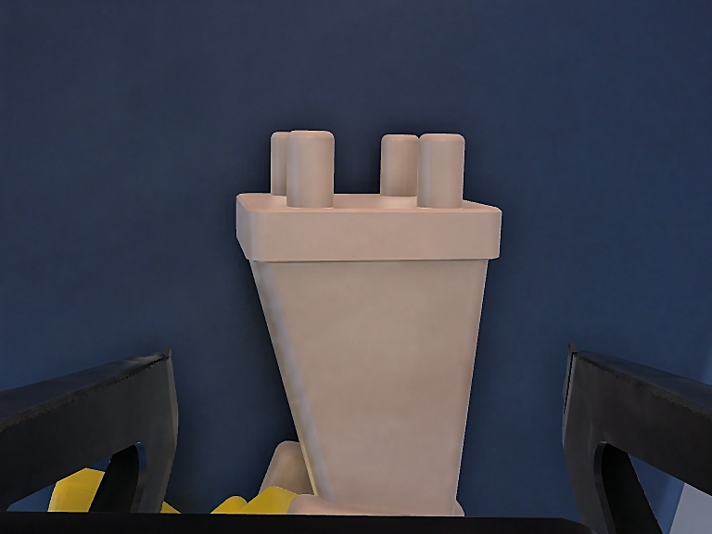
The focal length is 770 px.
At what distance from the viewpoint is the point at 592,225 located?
0.151 m

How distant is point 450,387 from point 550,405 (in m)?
0.043

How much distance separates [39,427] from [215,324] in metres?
0.071

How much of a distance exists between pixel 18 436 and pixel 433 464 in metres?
0.070

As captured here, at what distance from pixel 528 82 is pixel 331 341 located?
0.066 metres

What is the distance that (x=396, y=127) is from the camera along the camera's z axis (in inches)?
5.70

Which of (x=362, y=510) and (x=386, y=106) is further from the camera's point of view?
(x=386, y=106)

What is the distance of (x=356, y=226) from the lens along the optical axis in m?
0.112

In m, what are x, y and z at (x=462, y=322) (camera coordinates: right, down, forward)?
(0.016, 0.009, 0.120)

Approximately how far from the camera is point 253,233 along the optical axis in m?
0.110

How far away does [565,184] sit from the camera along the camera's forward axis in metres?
0.149

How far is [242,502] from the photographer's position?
144mm

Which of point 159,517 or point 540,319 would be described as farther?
point 540,319

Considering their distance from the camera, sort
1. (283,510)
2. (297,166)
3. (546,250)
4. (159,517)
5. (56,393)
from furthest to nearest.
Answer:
(546,250), (283,510), (297,166), (56,393), (159,517)

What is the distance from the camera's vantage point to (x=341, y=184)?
5.73 inches

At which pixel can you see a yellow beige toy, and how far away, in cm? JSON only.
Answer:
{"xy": [356, 362], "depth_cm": 11.8}

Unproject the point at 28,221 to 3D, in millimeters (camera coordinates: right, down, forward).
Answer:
(-60, -8, 142)

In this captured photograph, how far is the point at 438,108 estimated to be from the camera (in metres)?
0.145
